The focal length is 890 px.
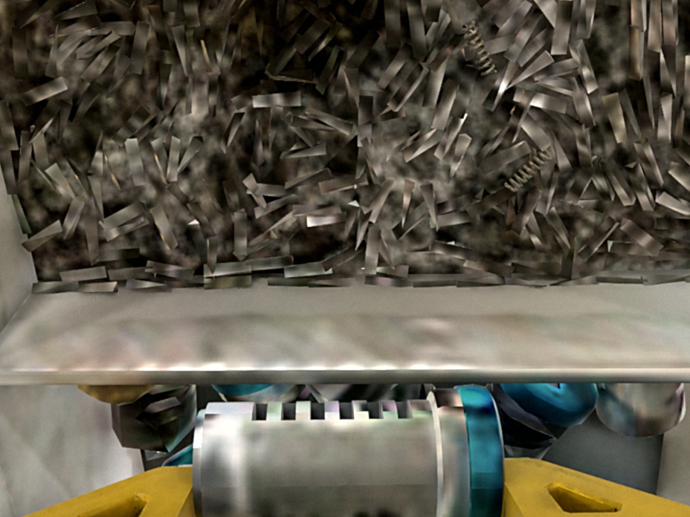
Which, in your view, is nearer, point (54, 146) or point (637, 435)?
point (54, 146)

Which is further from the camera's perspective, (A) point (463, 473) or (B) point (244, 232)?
(B) point (244, 232)

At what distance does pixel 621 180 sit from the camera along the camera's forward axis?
9.7 centimetres

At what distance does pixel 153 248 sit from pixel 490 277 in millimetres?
40

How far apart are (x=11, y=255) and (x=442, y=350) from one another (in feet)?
0.167

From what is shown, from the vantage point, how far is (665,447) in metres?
0.142

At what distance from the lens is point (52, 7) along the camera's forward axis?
96 millimetres

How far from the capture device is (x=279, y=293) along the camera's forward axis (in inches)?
4.12

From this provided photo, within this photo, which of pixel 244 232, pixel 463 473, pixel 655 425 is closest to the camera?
pixel 463 473

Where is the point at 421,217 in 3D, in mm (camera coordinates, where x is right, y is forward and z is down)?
(9, 101, -5)

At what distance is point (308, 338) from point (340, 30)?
35 mm

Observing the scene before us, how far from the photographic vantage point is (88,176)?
102 millimetres

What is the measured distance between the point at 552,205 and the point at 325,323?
0.096 feet

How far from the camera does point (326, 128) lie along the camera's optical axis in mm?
104

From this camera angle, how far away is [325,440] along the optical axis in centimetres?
8.6

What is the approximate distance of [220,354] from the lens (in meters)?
0.094

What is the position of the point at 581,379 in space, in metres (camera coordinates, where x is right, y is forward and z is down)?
(0.023, 0.089, 0.012)
